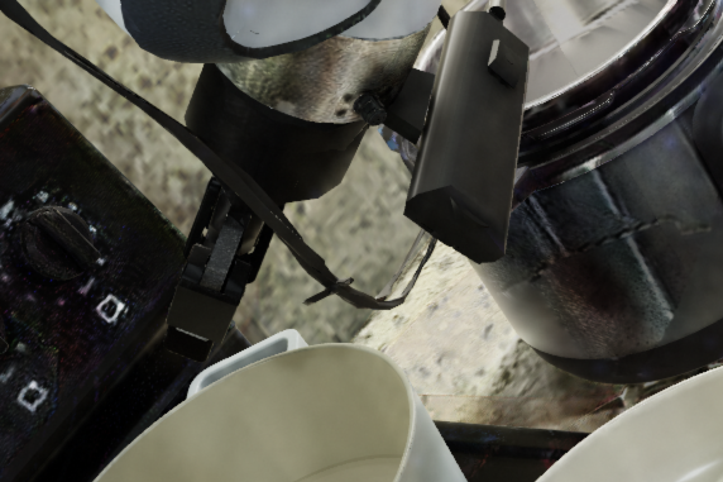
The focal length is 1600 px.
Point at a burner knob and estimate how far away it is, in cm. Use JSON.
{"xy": [58, 228], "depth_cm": 92.1}
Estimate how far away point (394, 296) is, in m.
1.274
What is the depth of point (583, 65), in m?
1.110
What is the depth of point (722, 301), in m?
0.969
